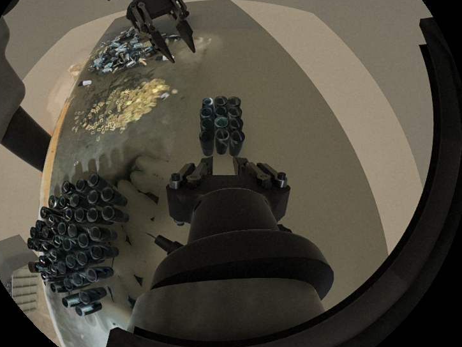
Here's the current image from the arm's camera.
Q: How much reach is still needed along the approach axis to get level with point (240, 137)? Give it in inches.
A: About 1.9 in
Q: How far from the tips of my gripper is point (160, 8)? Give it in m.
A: About 0.254 m
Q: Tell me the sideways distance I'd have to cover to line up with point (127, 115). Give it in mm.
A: 205 mm to the left
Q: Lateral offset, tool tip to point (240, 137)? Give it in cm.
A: 3.0 cm to the right
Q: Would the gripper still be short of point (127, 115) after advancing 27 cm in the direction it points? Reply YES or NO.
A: NO
